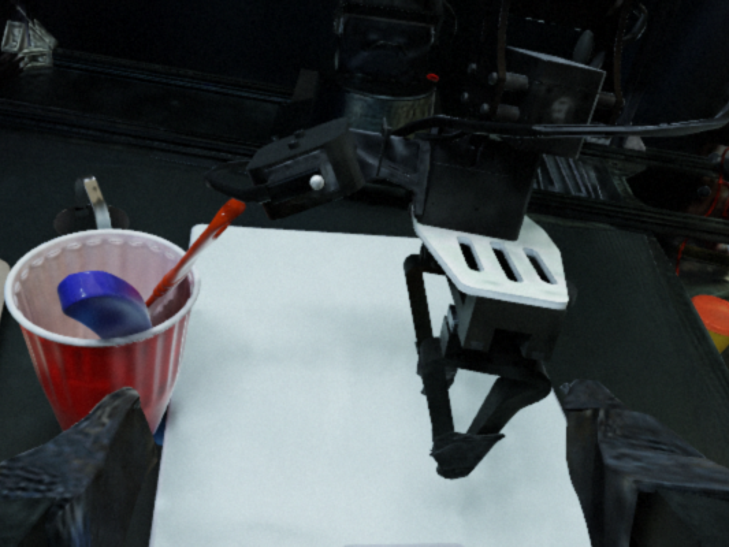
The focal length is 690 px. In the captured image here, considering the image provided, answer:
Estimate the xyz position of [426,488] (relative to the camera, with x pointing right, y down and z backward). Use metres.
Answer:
(0.038, 0.133, -0.423)

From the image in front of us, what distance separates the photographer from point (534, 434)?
18.68 inches

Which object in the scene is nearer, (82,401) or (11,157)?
(82,401)

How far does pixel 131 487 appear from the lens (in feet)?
0.329

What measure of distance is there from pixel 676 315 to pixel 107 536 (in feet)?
2.064

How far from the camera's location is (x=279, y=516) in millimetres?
392

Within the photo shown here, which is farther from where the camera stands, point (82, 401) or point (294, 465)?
point (294, 465)

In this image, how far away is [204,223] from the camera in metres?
0.627

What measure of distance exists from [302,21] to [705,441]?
2.190ft

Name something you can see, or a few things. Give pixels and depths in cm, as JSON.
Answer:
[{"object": "blue handled utensil", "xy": [92, 293], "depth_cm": 29.0}, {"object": "orange utensil", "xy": [203, 242], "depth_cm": 31.9}]

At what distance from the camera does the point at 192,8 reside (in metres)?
0.847

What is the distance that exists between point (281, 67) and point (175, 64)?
138mm

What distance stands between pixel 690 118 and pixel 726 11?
0.441 feet

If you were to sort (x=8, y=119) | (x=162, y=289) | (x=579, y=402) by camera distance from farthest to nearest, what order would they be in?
1. (x=8, y=119)
2. (x=162, y=289)
3. (x=579, y=402)

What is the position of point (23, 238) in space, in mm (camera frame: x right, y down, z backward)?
(-283, -29, -568)

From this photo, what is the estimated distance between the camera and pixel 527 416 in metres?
0.487

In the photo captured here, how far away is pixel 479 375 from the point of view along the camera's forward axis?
51.3 centimetres

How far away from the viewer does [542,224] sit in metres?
0.725
